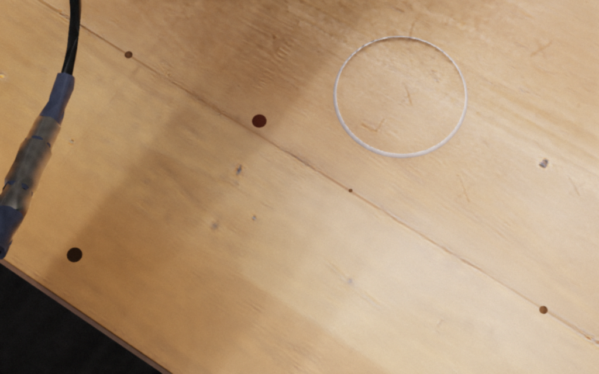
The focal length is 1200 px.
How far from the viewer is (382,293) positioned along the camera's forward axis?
2.199 feet

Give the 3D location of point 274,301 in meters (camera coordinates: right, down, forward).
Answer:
(-0.014, 0.064, 0.669)

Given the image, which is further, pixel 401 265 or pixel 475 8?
pixel 475 8

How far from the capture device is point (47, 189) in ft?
2.279

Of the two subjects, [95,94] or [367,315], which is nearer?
[367,315]

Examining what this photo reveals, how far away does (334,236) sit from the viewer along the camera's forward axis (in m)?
0.682

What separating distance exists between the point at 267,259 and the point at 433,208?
100 millimetres

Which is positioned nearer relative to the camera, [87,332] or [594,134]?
[594,134]

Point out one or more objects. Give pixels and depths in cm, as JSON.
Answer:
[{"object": "rubber band", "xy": [417, 154], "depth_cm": 69.8}]

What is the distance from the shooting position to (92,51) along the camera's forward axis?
2.383ft

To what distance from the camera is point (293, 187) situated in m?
0.693

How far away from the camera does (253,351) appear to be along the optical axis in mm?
659

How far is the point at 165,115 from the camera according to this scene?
0.710 m

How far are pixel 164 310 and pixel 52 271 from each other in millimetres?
68

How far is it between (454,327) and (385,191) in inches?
3.47

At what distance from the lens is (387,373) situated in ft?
2.146

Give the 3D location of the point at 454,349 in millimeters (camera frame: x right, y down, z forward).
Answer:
(85, 89, 658)
